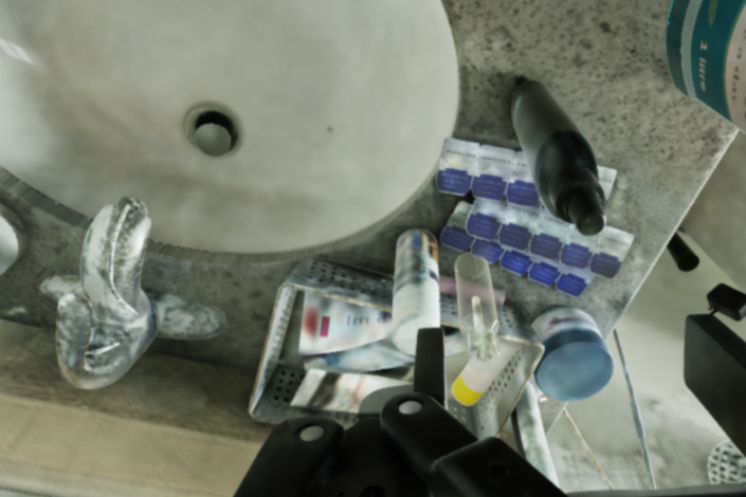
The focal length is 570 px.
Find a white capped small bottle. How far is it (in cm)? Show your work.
Location: (424, 263)
Edges: (394, 264), (437, 264)
Apparent size = 437 − 394 = 43 px
Actual size ≈ 3.4 cm
Distance = focal length × actual size ÷ apparent size = 570 × 3.4 ÷ 43 = 45.1 cm
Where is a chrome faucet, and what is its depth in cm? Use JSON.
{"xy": [102, 269], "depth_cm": 40.2}
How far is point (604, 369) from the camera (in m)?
0.507
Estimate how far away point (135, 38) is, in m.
0.544
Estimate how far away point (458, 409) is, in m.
0.576
